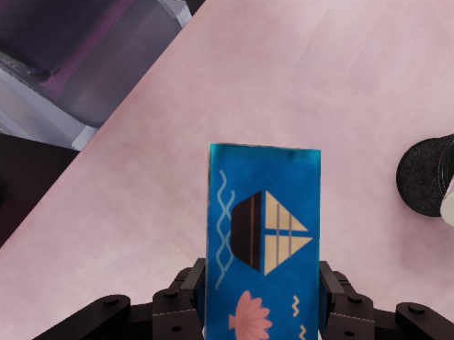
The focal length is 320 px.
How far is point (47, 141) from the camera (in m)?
0.701
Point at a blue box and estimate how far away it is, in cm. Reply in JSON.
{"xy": [253, 314], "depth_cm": 13.3}
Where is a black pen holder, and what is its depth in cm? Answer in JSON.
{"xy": [431, 162], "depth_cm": 28.4}
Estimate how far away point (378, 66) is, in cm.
34.8
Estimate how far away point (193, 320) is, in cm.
8.7
